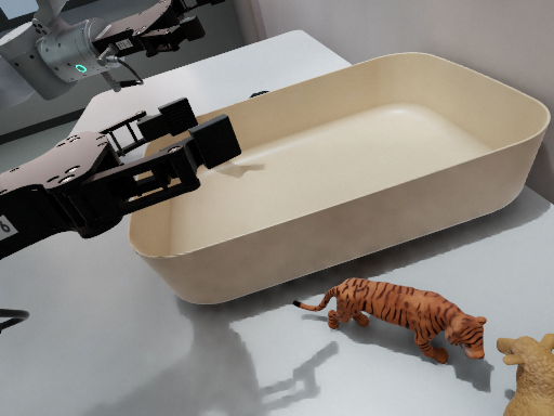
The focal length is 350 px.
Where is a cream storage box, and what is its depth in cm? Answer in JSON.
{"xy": [452, 138], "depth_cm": 39.3}
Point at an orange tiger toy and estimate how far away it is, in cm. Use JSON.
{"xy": [416, 316], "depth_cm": 20.6}
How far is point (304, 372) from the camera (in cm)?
24.2
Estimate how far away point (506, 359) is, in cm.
16.0
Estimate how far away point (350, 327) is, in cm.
25.9
